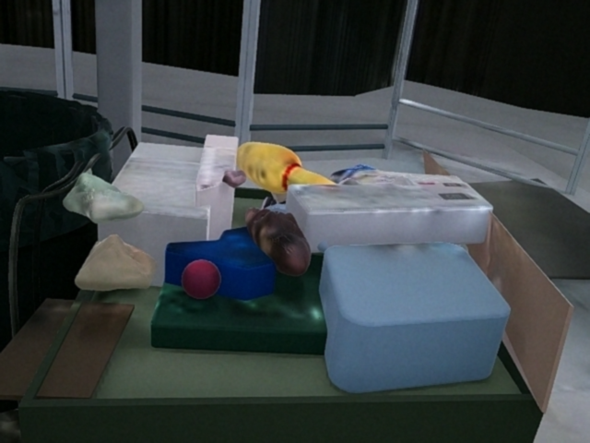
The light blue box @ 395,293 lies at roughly 12.3 inches from the camera.
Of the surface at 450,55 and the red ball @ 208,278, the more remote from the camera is the surface at 450,55.
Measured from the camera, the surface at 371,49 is 57.1 inches away.
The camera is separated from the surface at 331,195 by 15.5 inches.
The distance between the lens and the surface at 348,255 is 13.9 inches.
